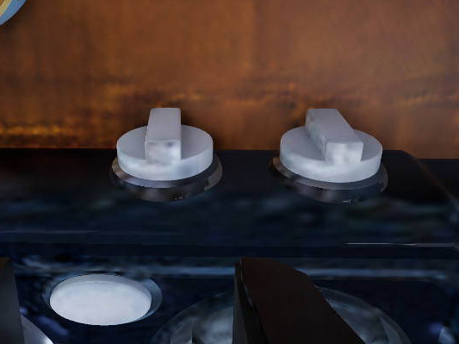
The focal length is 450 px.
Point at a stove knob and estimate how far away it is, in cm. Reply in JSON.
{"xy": [156, 149], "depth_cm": 11.9}
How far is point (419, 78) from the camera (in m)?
0.139
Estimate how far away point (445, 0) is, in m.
0.128
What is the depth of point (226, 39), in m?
0.135
